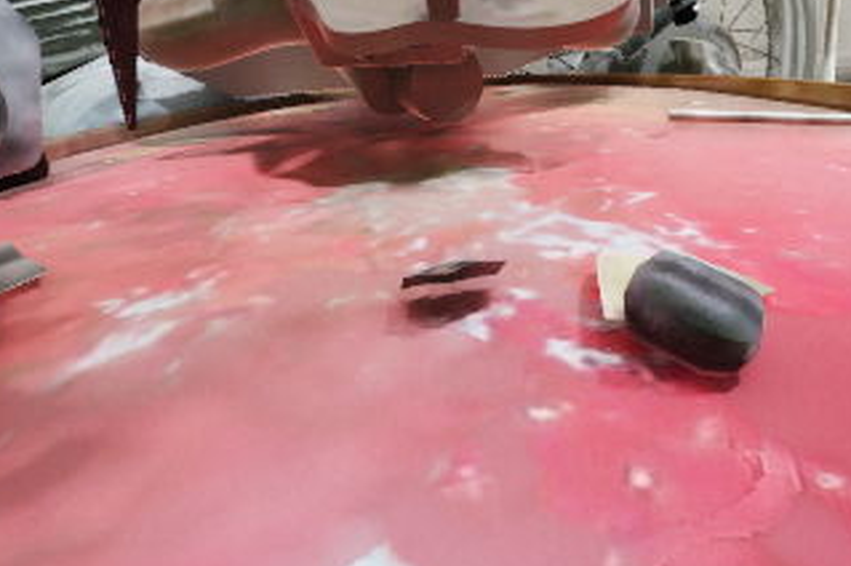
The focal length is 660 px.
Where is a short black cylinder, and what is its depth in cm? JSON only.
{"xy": [692, 329], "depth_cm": 11.8}
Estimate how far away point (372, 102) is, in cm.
33.6
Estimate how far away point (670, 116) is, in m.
0.329
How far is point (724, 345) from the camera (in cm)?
11.7
